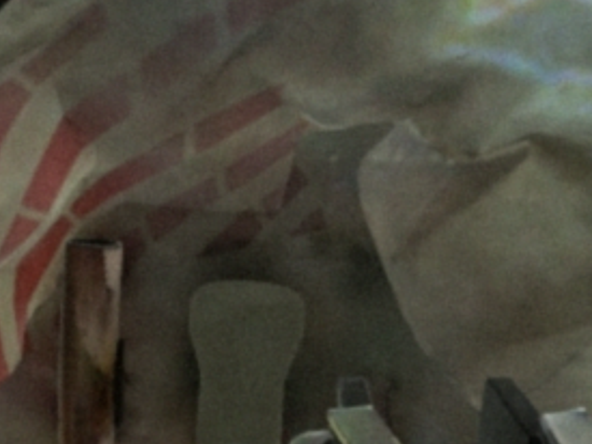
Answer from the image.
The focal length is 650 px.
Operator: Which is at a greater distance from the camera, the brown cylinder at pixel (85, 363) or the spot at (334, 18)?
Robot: The brown cylinder at pixel (85, 363), it's more distant.
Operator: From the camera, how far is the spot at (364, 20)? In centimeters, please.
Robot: Looks like 15.2 centimeters.
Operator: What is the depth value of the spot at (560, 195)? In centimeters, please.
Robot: I'd estimate 17.7 centimeters.
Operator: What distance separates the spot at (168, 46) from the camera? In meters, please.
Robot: It's about 0.177 meters away.
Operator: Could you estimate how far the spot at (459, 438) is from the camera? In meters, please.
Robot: I'd estimate 0.332 meters.
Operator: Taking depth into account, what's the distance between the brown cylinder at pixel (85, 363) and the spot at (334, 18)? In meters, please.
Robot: Roughly 0.172 meters in a straight line.
